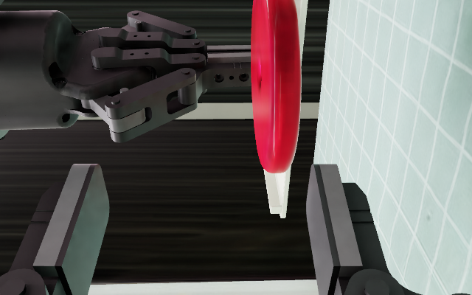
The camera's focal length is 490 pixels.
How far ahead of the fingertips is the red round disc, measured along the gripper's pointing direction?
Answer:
61 millimetres.
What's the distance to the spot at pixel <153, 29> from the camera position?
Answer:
345 millimetres.
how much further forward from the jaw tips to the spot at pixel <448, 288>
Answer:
88 millimetres.
